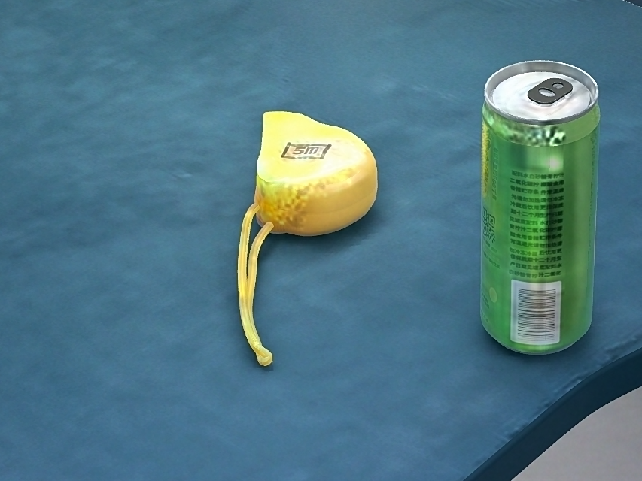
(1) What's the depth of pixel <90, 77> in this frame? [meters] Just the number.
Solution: 1.5
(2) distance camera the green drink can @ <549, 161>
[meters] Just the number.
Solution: 1.2
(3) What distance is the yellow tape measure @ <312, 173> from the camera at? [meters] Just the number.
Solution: 1.4
